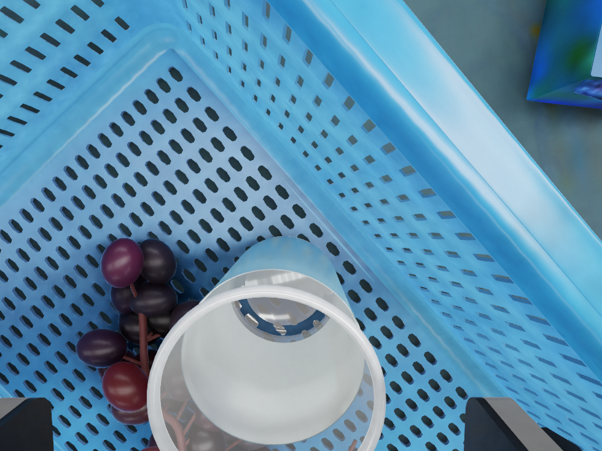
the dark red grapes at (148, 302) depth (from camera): 18 cm
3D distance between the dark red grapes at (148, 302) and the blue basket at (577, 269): 15 cm
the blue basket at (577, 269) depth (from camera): 9 cm
